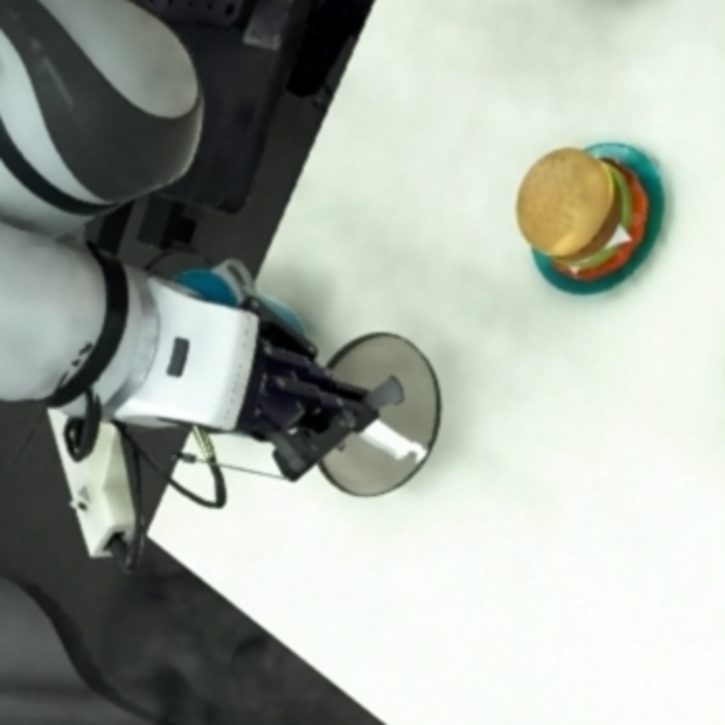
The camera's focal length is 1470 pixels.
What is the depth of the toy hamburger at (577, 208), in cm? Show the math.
Actual size: about 8.1 cm
Opposite edges: (527, 170), (632, 249)
Apparent size = sqrt((632 - 527)^2 + (249 - 170)^2) = 131 px
Distance from the camera = focal length * actual size / apparent size = 1470 * 8.1 / 131 = 90.9 cm
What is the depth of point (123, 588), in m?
2.386
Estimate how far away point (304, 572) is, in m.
1.067
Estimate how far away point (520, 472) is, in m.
0.961
